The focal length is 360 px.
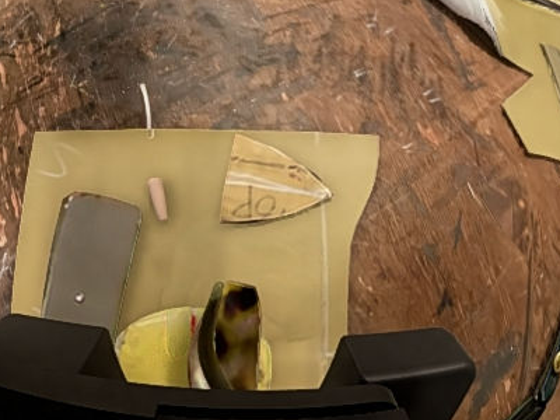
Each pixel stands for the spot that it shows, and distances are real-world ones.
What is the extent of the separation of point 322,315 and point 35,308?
0.171 metres

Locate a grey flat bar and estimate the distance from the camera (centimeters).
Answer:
(101, 233), 19.0 centimeters

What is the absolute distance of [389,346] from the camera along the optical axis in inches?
1.92

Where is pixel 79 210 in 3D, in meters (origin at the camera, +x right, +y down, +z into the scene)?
(-0.119, 0.002, 0.191)

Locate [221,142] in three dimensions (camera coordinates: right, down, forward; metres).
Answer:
(-0.036, -0.042, 0.221)

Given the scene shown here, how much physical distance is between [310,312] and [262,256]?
0.043 meters

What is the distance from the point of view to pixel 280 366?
0.636 feet

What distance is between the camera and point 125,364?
6.90 inches

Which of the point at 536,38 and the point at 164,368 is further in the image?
the point at 536,38

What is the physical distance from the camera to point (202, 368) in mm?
138

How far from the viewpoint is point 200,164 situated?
0.705ft

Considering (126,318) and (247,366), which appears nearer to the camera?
(247,366)

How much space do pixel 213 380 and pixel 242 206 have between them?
4.05 inches

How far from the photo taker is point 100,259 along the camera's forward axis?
187 mm

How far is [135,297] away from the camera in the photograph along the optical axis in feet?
0.621

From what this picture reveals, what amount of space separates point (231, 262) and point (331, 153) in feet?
0.308

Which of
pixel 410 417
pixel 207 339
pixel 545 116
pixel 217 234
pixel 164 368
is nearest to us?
pixel 410 417

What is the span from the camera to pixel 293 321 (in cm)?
20.1
